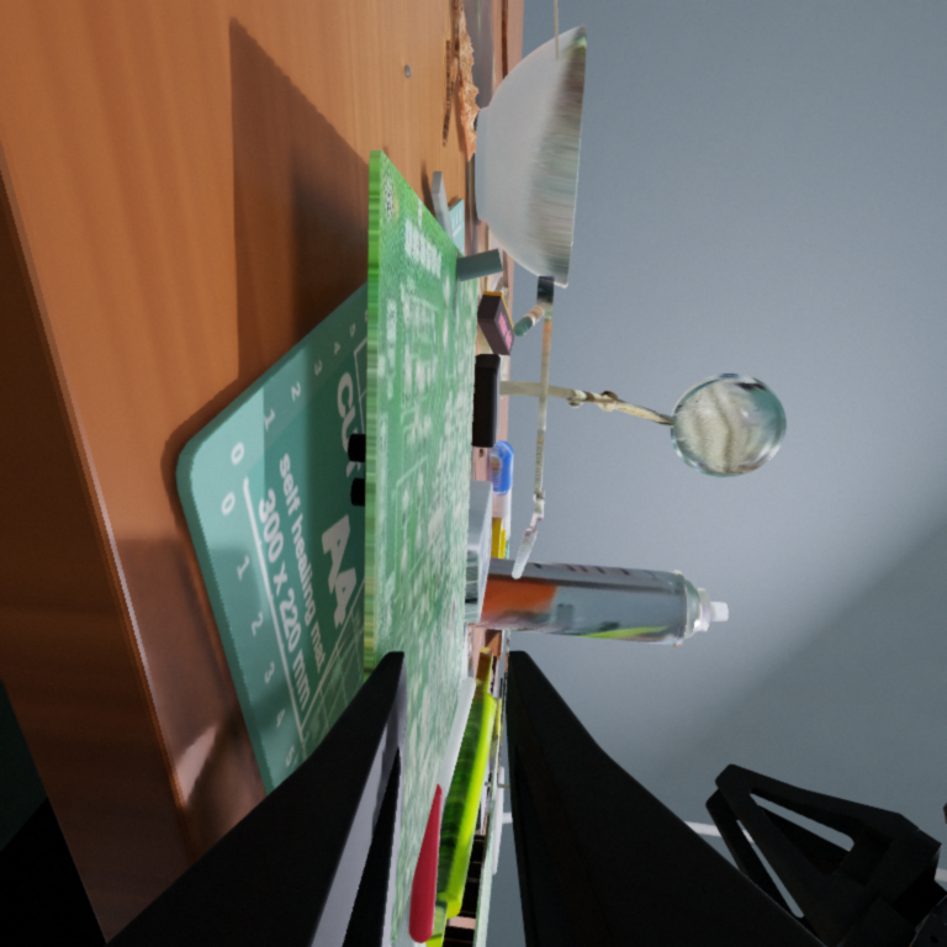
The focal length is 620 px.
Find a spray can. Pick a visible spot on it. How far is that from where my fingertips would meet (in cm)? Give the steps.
Where the fingertips would meet: pixel (456, 679), depth ≈ 10.8 cm
Spray can: pixel (560, 601), depth ≈ 37.9 cm
Ahead = object depth − fingertip depth = 37.9 − 10.8 = 27.1 cm
Right of the fingertips ≈ 5.6 cm
Down from the fingertips ≈ 4.2 cm
Straight-line distance = √(ahead² + right² + down²) = √(27.1² + 5.6² + 4.2²) = 28.0 cm
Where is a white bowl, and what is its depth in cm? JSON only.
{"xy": [527, 160], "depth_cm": 26.5}
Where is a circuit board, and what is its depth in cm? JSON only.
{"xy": [407, 442], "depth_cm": 11.2}
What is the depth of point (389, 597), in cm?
10.5
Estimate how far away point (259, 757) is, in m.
0.091
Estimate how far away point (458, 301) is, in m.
0.163
